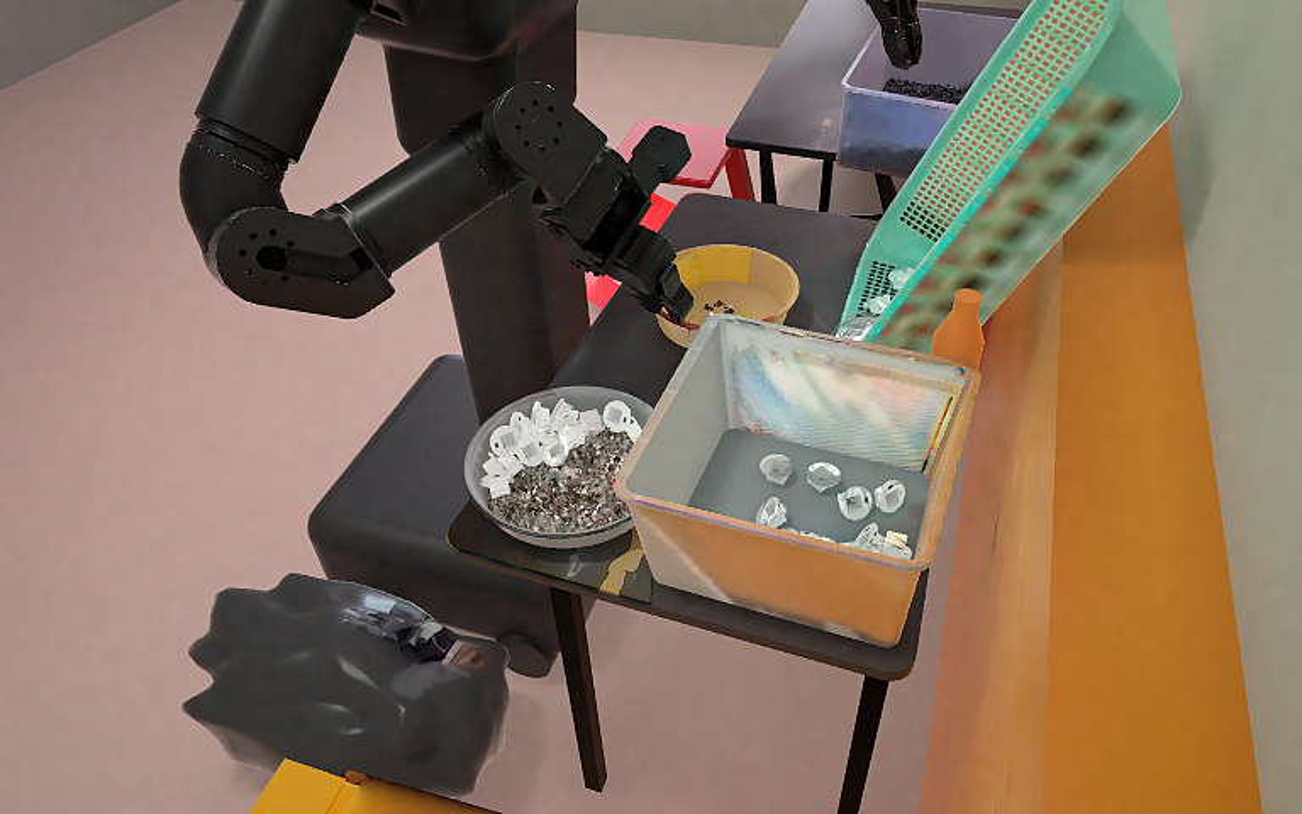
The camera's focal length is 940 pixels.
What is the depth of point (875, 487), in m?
1.03
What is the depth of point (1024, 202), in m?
0.91
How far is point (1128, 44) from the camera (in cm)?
80.6
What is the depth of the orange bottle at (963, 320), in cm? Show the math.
Actual size ≈ 7.3 cm
Endpoints: (953, 359), (972, 290)
Size in the image = √((972 - 953)² + (359 - 290)²) = 72 px
Distance from the camera = focal length · actual size / size in the image = 940 · 7.3 / 72 = 95.3 cm
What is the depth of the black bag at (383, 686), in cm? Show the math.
Actual size ≈ 44.2 cm
Endpoints: (195, 661), (509, 704)
Size in the image = √((509 - 195)² + (704 - 661)²) = 317 px
Distance from the camera = focal length · actual size / size in the image = 940 · 44.2 / 317 = 131.1 cm
